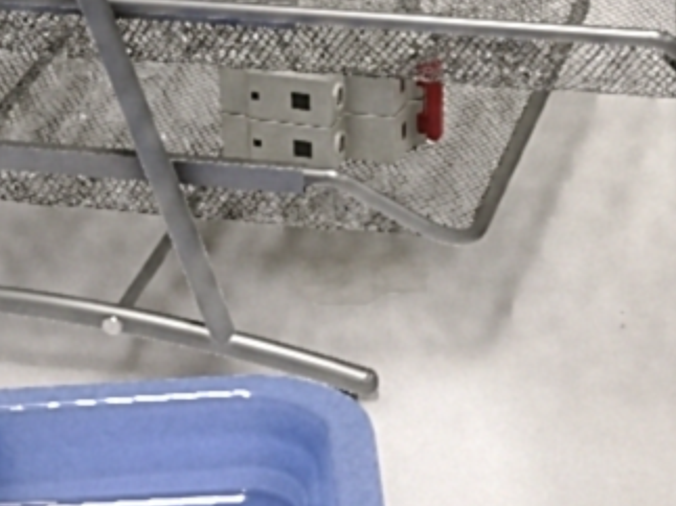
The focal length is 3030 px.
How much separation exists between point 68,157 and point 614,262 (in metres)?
0.211

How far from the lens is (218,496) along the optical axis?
0.941 meters

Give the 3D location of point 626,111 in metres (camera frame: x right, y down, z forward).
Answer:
(0.115, -0.056, 1.202)

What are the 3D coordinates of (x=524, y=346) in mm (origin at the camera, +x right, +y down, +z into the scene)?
(63, 32, 1032)

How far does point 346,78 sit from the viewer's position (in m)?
1.044

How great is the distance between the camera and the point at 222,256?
1100 millimetres

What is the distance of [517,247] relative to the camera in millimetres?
1098

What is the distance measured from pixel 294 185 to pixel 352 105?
7.6 centimetres

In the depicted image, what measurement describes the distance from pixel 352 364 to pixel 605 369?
86mm

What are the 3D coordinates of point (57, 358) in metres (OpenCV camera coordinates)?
(-0.096, 0.036, 1.035)

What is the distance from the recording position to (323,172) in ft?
3.209

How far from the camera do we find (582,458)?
96.4cm

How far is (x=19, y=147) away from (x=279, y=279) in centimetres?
12.6

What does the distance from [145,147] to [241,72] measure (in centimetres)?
7.7

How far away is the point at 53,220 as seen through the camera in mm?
1131

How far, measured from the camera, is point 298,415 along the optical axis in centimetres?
93.4

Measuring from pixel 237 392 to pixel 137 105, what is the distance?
10.2 cm

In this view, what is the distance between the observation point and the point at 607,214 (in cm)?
112.0
